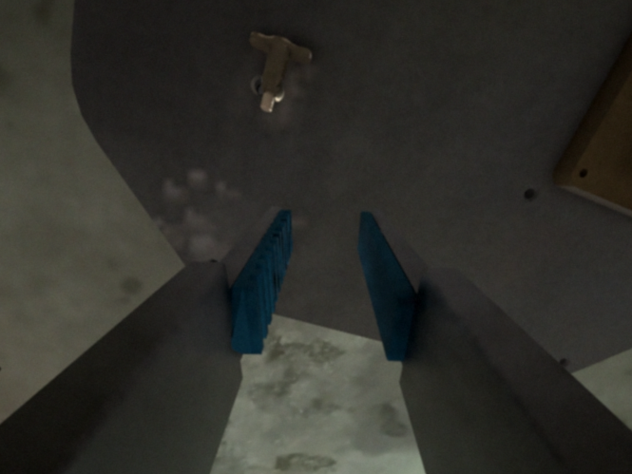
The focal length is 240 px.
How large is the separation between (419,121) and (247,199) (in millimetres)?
141

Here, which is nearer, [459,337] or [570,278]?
[459,337]

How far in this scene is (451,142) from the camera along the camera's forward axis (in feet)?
0.582

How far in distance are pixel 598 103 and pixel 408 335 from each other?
0.845ft

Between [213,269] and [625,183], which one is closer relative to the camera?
[213,269]

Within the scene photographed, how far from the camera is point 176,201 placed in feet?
0.595

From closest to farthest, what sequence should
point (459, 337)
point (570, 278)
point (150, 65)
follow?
point (459, 337) → point (150, 65) → point (570, 278)

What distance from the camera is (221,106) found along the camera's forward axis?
0.538 feet

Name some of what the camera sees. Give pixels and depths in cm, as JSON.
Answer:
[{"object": "flanged fitting", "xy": [277, 68], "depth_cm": 14.2}]

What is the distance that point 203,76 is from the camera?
15.8cm

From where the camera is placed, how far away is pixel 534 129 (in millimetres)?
177

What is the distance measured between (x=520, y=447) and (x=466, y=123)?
20.9cm

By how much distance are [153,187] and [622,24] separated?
0.354 metres

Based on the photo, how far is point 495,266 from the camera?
21.0cm

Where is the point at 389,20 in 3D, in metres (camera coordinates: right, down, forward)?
(0.048, -0.144, 0.153)

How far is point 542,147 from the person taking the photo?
0.595 feet

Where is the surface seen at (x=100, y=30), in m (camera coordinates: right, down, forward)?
(-0.135, -0.129, 0.149)

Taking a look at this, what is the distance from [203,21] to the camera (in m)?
0.149
